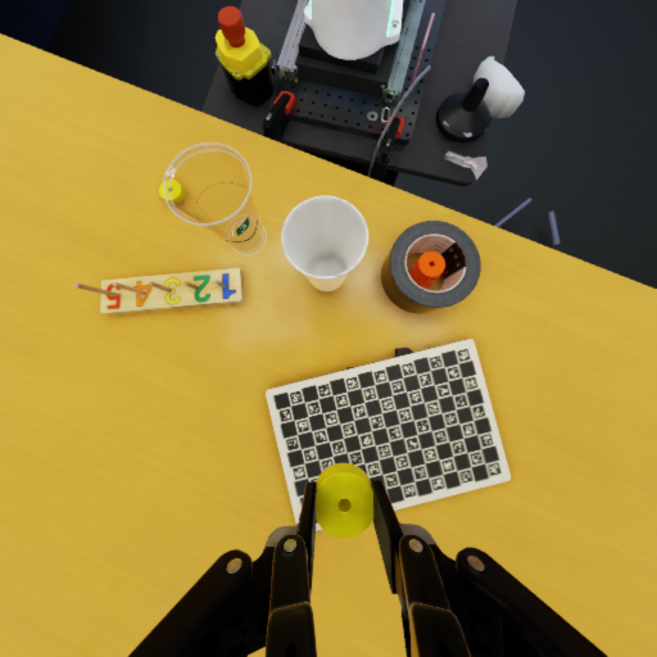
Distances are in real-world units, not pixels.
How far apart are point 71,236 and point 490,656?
0.587m

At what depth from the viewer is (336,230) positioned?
24.8 cm

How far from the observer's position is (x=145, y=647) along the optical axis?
0.050 metres

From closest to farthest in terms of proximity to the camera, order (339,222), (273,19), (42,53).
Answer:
1. (339,222)
2. (42,53)
3. (273,19)

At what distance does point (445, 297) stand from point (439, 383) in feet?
0.387

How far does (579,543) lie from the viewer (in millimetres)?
269

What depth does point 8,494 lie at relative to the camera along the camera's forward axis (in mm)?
285

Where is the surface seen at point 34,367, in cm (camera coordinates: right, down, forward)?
(-44.6, 5.9, 30.2)

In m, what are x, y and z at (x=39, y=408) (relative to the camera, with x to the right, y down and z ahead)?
(-0.430, 0.119, 0.296)

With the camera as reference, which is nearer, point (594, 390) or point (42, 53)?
point (594, 390)

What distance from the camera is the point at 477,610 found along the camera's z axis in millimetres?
62

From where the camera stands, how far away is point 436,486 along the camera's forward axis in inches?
10.72

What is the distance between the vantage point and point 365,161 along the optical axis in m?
0.415

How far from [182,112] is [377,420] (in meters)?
0.592

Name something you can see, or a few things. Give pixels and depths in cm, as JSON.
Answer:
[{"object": "clear plastic cup", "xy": [208, 176], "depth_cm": 24.5}, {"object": "wooden number board", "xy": [143, 288], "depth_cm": 30.0}, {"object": "emergency stop button", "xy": [249, 82], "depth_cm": 38.6}, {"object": "white cup", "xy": [324, 226], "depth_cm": 24.5}, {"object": "dark tape roll", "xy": [456, 263], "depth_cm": 27.4}]

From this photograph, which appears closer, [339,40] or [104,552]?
[104,552]

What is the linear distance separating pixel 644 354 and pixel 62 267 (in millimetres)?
895

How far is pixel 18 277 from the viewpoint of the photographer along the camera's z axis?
1.038 ft
